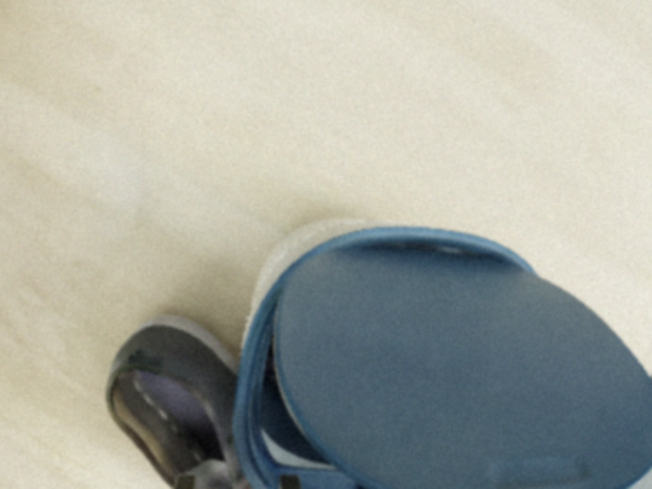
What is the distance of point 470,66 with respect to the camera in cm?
31.6

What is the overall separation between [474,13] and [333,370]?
0.995 ft

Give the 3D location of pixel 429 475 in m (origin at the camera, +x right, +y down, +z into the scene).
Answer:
(0.021, 0.046, 0.086)

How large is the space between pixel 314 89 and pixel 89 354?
0.242m

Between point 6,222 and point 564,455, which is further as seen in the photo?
point 6,222

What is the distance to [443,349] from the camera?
126 millimetres

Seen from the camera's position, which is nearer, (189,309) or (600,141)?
(189,309)

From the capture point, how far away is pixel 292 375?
0.350 feet

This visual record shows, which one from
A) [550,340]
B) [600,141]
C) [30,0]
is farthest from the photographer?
[600,141]

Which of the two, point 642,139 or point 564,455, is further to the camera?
point 642,139

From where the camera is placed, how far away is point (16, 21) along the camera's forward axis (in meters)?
0.271

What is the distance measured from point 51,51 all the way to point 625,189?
460 mm

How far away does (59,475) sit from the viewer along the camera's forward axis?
30.5 centimetres

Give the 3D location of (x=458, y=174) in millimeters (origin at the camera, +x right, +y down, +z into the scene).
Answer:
(93, -46, 320)

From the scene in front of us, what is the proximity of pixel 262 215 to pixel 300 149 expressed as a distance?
50 millimetres

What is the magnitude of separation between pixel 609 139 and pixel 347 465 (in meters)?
0.358

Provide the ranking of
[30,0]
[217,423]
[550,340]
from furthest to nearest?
[30,0] > [217,423] > [550,340]

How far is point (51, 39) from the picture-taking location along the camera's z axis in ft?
0.906

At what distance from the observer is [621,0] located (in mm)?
330

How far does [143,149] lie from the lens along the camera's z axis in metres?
0.293

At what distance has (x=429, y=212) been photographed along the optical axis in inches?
12.59

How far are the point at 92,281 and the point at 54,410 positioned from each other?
0.109 m

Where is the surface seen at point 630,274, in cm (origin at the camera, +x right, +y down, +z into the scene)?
(25.7, 3.5, 34.8)
